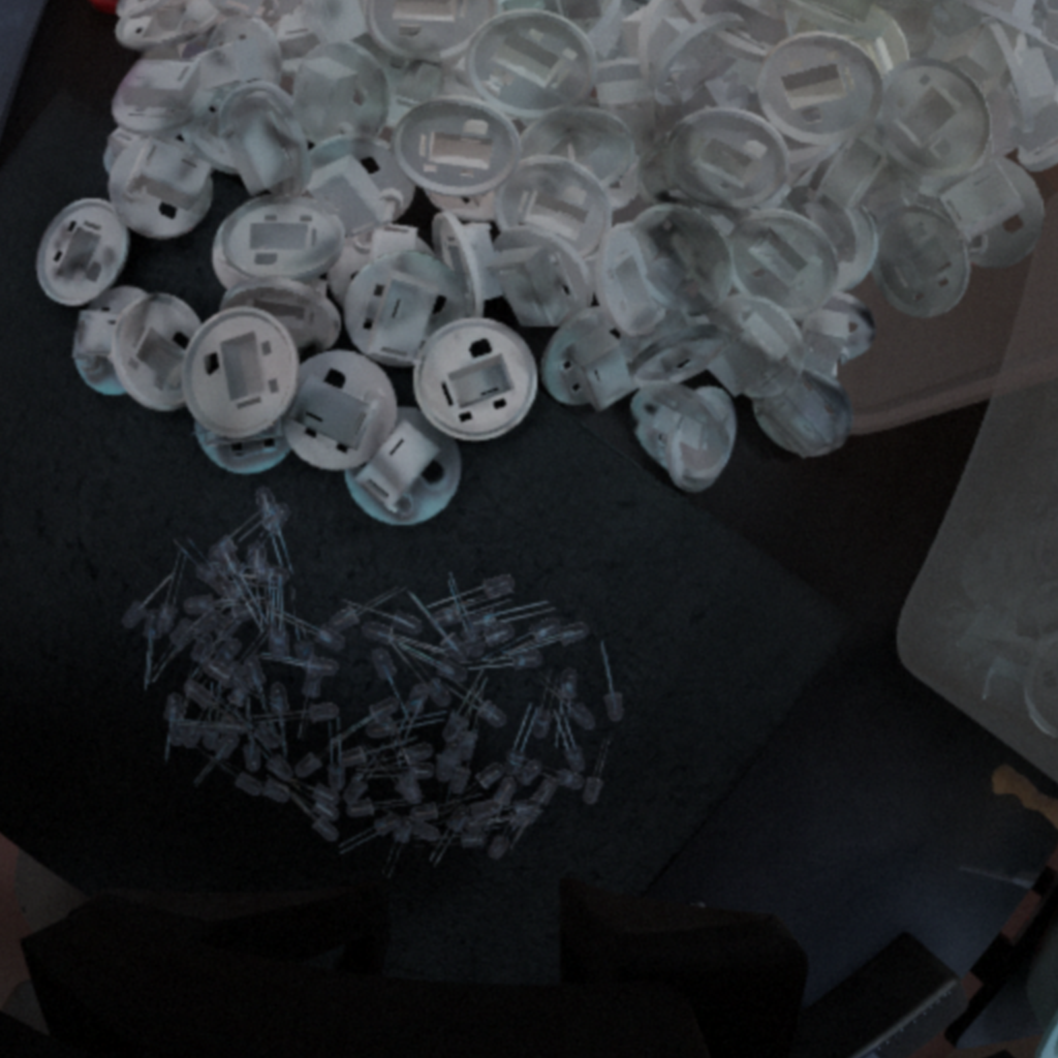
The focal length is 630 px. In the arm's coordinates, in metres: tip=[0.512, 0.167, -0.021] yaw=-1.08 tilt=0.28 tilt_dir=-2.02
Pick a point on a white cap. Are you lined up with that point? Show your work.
White cap: pixel (242, 350)
Going straight down, the gripper lands at: (455, 762)
Error right in the image ≈ -0.056 m
Error up in the image ≈ 0.126 m
Image right, in the arm's axes = (cos(yaw), sin(yaw)) = (cos(-1.08), sin(-1.08)) = (0.471, -0.882)
Image up, in the arm's axes = (-sin(yaw), cos(yaw)) = (0.882, 0.471)
Move = error right × image right + error up × image up = -0.056 × (0.471, -0.882) + 0.126 × (0.882, 0.471) = (0.085, 0.109) m
Target = tip + move = (0.512, 0.167) + (0.085, 0.109) = (0.597, 0.276) m
Distance to move = √(0.085² + 0.109²) = 0.138 m
Lined up (within 0.02 m)? 0.138 ≥ 0.02, so no
